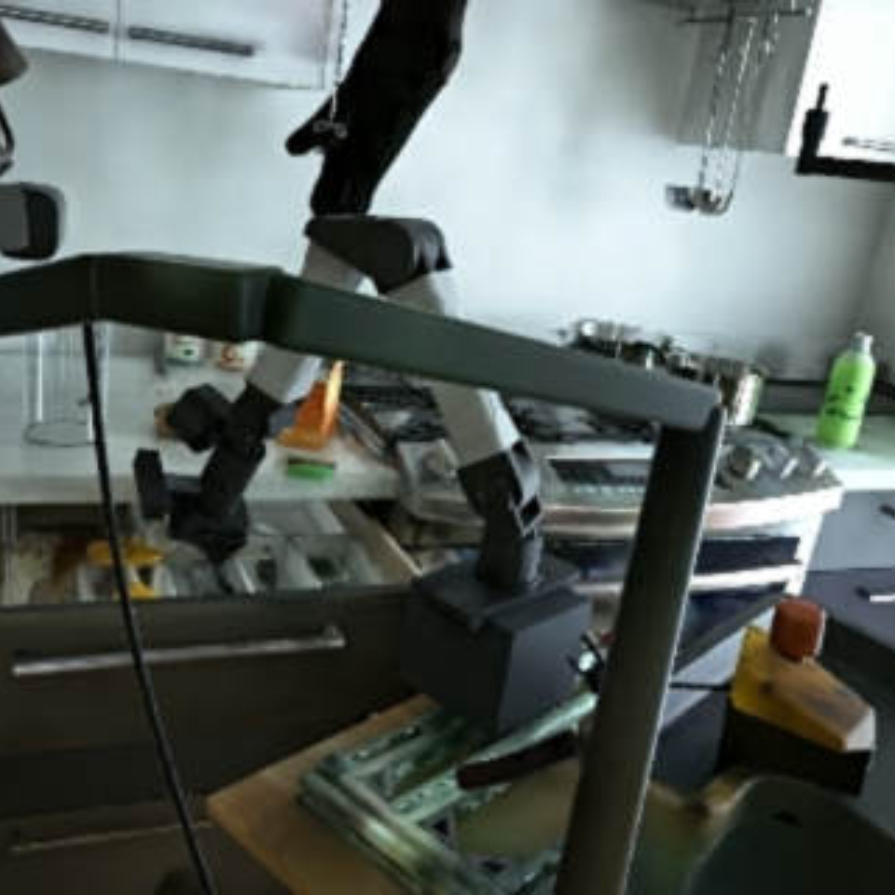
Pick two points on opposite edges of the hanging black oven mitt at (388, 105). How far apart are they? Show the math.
Physical span ~ 13.7 cm
Opposite edges: (344, 78), (416, 122)
Span in pixels = sqrt((416 - 344)**2 + (122 - 78)**2) = 84 px
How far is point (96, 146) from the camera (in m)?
1.69
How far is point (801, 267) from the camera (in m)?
2.29
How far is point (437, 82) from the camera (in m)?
1.44
